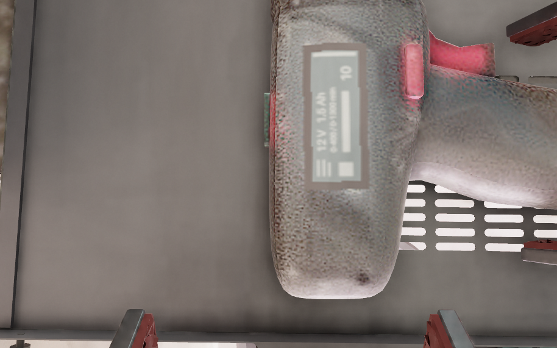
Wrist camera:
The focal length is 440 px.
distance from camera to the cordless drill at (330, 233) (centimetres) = 16.2
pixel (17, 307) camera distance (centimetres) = 21.4
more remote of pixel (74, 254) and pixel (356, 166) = pixel (74, 254)
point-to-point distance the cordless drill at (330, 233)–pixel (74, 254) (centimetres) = 13.0
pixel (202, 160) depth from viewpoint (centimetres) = 22.0
